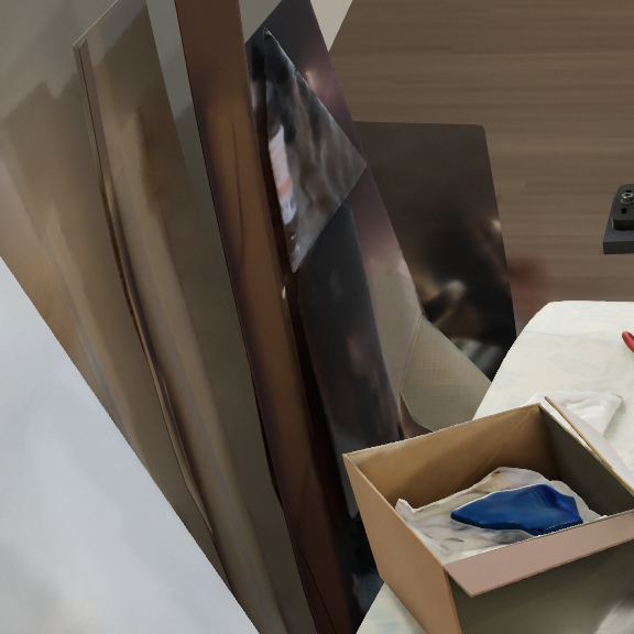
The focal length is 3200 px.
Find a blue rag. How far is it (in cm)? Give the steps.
Location: (540, 499)
Edges: (463, 523), (575, 502)
Size in the image = √((575 - 463)² + (523 - 502)²) = 114 px
Physical size ≈ 8.0 cm
Distance = focal length × physical size / size in the image = 3200 × 8.0 / 114 = 224.6 cm
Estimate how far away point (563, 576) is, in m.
2.157
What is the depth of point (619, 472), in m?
2.207
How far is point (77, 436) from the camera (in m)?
2.963
